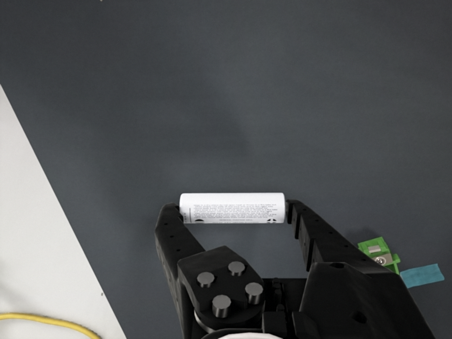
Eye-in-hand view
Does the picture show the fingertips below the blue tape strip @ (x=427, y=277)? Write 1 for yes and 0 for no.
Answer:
0
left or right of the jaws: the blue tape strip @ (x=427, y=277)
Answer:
Right
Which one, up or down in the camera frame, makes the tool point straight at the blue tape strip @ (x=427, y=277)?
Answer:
Down
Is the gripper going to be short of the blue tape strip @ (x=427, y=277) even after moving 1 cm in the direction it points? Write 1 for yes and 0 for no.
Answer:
1
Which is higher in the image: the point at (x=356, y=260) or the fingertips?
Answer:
The fingertips
